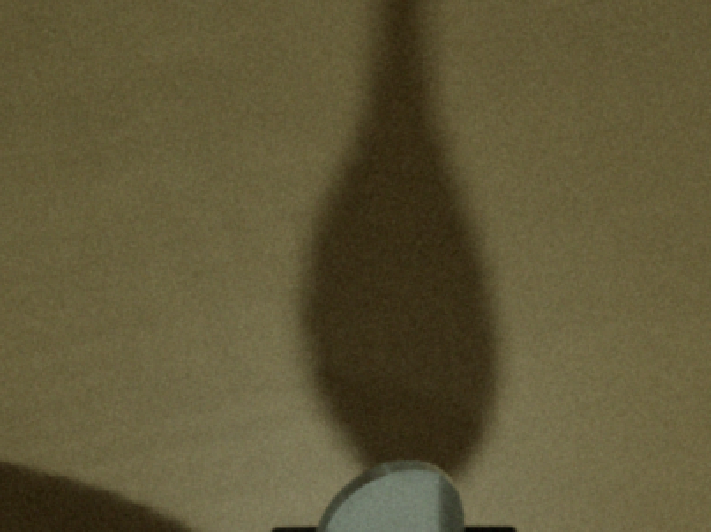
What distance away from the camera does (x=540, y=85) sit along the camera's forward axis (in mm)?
259

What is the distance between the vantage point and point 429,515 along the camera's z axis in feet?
0.472

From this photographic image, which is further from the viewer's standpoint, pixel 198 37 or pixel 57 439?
pixel 57 439

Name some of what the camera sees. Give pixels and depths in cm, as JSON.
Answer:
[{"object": "white plastic spoon", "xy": [387, 517], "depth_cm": 14.2}]

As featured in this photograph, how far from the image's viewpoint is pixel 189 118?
0.858ft

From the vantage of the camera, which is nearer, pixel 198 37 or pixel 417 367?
pixel 198 37

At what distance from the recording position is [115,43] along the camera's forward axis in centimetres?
25.7

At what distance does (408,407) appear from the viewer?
28.3cm

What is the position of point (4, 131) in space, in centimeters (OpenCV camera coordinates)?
(-5.4, -2.1, 26.3)

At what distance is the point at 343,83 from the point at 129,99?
33 millimetres

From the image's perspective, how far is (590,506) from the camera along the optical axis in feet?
0.954

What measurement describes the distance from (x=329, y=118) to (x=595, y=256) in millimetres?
49

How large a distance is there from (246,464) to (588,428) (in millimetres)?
58

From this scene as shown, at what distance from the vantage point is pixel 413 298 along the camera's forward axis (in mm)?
274

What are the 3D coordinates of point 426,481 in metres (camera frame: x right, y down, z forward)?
(0.006, 0.018, 0.141)

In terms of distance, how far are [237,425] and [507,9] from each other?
8.4cm

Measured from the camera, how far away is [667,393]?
28.1 centimetres
